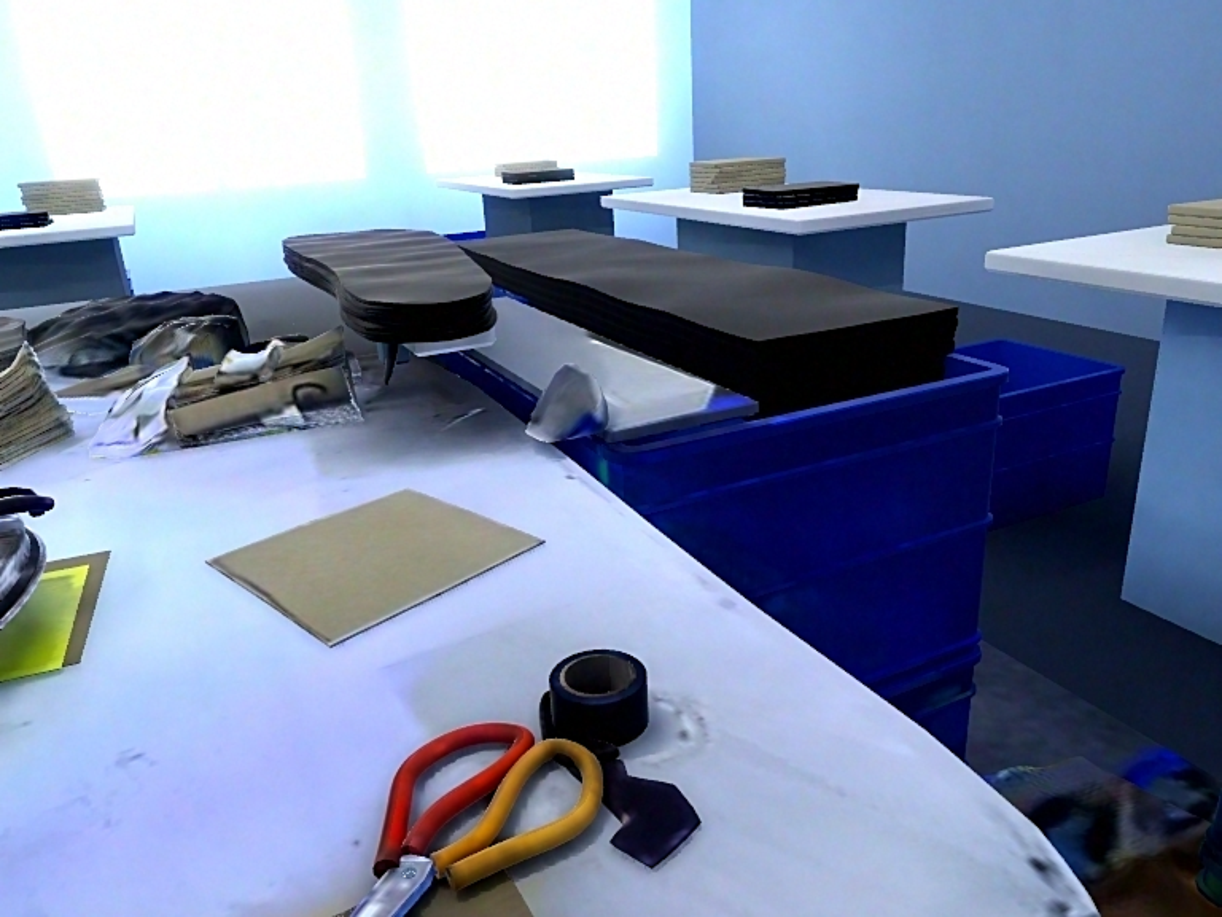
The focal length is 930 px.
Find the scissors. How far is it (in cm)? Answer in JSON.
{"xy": [460, 868], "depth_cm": 41.9}
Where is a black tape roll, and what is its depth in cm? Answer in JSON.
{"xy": [605, 699], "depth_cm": 50.5}
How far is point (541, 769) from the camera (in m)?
0.499
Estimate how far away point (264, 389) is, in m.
1.071
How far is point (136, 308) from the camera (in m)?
1.548
